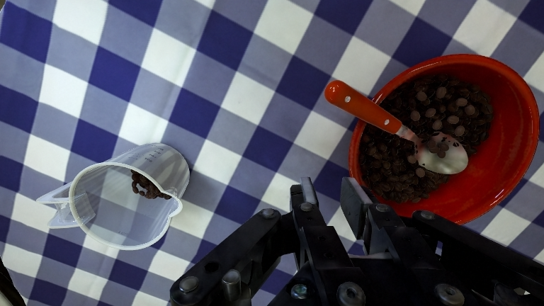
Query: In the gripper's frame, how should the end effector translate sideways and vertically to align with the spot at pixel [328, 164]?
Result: Right: 0.03 m and down: 0.03 m.
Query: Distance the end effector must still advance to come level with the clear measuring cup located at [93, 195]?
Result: Approximately 0.06 m.
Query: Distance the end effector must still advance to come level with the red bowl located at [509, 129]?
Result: Approximately 0.08 m.
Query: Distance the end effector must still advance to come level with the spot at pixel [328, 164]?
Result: Approximately 0.12 m.
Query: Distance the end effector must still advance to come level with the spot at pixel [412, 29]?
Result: Approximately 0.12 m.
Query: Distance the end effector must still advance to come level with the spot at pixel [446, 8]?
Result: Approximately 0.12 m.
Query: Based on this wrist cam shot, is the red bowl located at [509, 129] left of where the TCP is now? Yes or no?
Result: no
